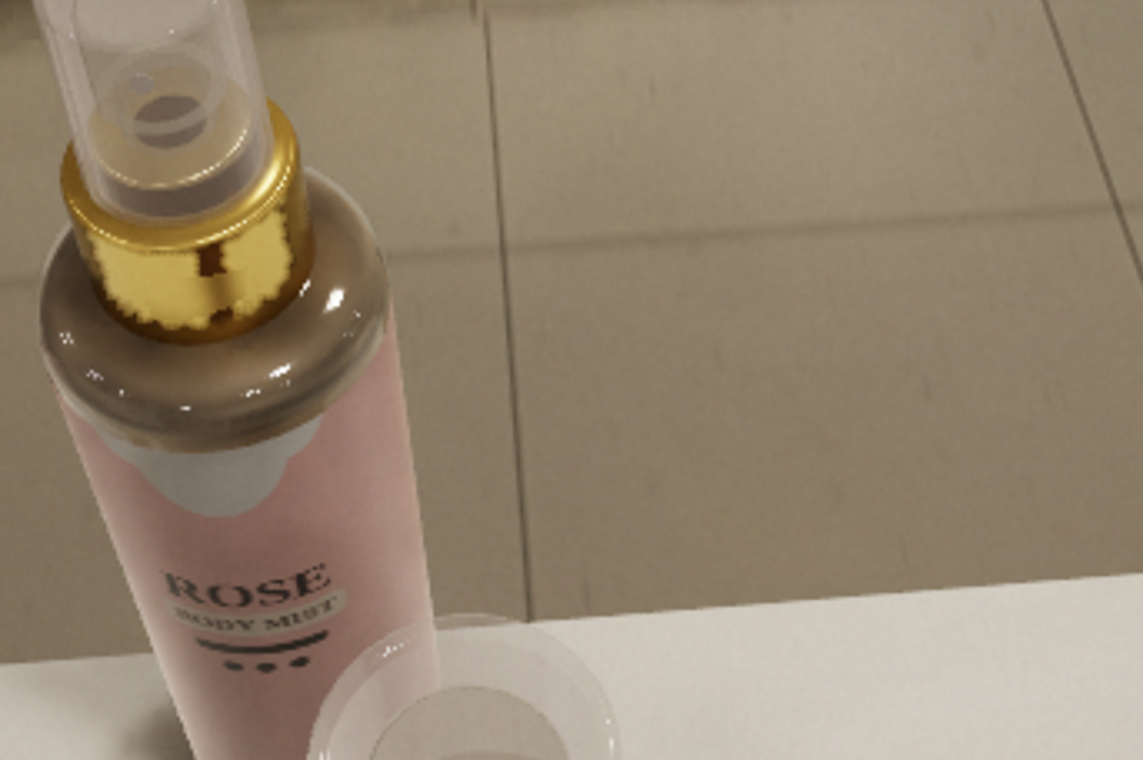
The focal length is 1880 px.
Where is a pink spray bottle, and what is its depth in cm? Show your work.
Location: (314, 535)
Edges: (100, 505), (409, 437)
Apparent size = sqrt((409 - 100)^2 + (505 - 437)^2) = 316 px
Actual size: about 4.0 cm
Depth = focal length * actual size / apparent size = 1880 * 4.0 / 316 = 23.8 cm
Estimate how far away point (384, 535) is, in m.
0.249
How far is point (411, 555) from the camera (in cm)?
26.3
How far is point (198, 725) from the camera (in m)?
0.279
